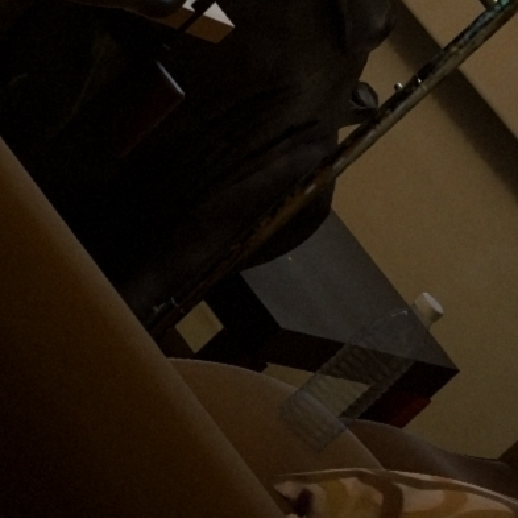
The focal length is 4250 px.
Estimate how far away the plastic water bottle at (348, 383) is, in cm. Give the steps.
Actual size ~ 17.5 cm
Edges: (294, 435), (422, 313)
Size in pixels = sqrt((422 - 294)**2 + (435 - 313)**2) = 177 px
Distance from the camera = focal length * actual size / size in pixels = 4250 * 17.5 / 177 = 420.2 cm
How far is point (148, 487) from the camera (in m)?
2.95
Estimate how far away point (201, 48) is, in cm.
449.4
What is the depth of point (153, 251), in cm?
458.9
